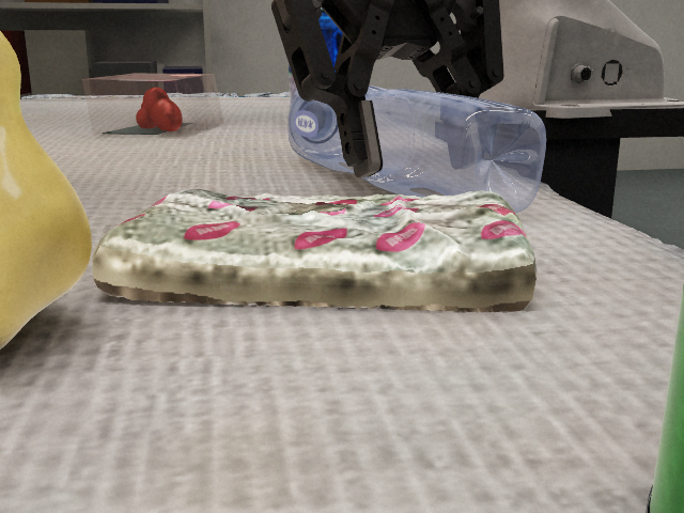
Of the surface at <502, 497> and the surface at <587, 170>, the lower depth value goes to the surface at <502, 497>.
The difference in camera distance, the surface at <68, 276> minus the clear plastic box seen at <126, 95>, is -424 mm.
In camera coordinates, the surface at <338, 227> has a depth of 264 mm.
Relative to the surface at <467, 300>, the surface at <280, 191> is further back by 185 mm.
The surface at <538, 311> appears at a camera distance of 238 mm.
